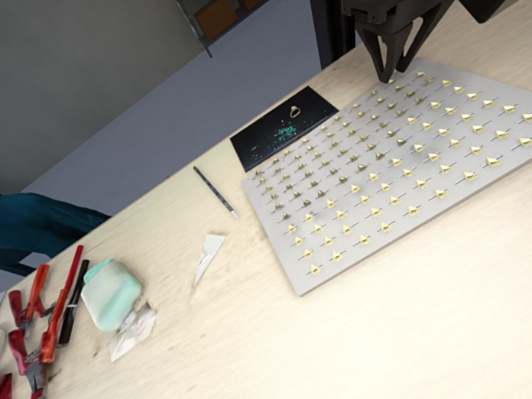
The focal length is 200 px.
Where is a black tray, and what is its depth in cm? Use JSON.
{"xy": [264, 137], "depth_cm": 35.4}
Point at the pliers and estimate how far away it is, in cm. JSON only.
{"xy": [25, 316], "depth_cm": 37.4}
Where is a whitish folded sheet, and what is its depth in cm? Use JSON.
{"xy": [139, 329], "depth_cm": 27.8}
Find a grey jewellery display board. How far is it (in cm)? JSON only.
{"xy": [454, 183], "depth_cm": 19.5}
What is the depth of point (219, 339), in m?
0.230
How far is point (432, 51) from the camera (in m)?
0.296
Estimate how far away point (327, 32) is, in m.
0.691
